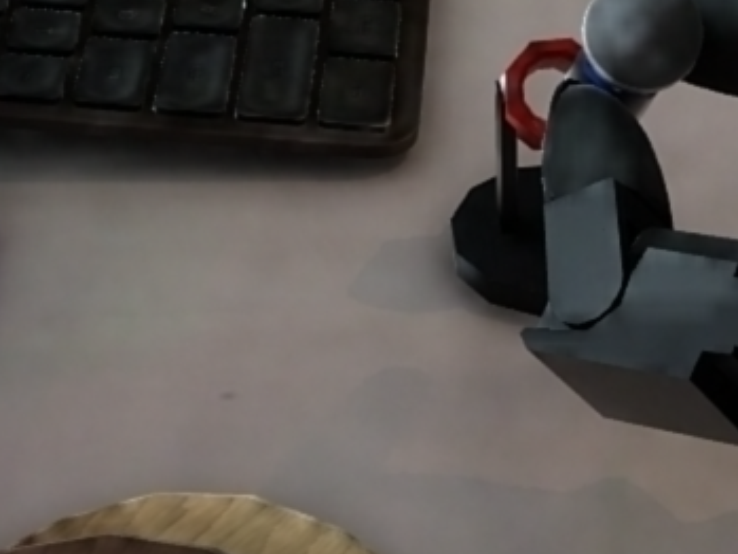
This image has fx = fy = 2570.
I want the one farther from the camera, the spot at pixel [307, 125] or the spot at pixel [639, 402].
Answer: The spot at pixel [307, 125]
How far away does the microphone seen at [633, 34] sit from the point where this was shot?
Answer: 435 millimetres
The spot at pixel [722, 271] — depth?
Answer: 408 millimetres
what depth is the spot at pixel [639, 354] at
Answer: 409 millimetres
